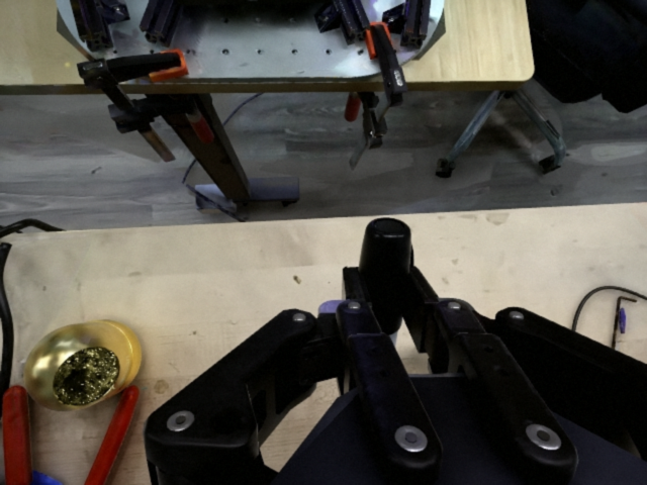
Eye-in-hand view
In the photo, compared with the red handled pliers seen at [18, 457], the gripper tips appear higher.
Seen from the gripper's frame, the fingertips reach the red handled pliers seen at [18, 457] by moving 27.3 centimetres to the left, 19.2 centimetres down and 8.2 centimetres forward.
